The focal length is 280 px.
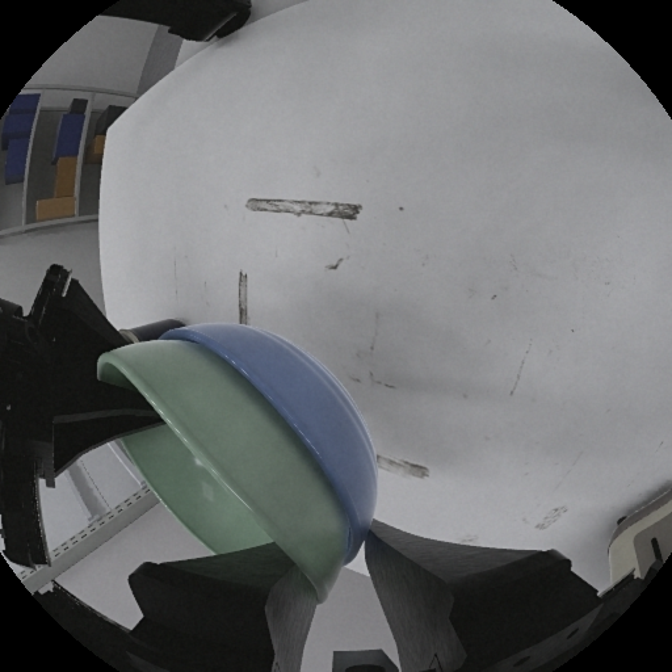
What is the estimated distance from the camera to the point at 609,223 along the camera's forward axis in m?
0.11

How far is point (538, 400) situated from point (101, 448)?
154.7 centimetres

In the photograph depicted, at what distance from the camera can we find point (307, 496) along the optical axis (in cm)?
6.1

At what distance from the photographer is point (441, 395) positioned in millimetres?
211

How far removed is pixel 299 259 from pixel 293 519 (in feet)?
0.69

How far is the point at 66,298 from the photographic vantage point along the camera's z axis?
0.275ft

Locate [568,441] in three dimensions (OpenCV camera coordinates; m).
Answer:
(0.202, 0.092, 0.166)

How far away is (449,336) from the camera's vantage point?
19.5 cm

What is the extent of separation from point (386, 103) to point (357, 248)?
0.411 feet

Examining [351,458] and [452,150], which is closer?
[351,458]

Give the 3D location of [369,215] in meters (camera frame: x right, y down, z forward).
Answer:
(0.025, -0.091, 0.195)

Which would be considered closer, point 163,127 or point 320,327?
point 320,327

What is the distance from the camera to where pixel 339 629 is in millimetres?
486

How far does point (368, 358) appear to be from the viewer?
232 millimetres

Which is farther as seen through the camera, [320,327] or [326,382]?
[320,327]

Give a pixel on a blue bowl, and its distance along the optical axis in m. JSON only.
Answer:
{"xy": [324, 416], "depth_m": 0.078}

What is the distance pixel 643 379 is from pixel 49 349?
0.38 metres

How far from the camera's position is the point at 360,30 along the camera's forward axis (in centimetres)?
13.5
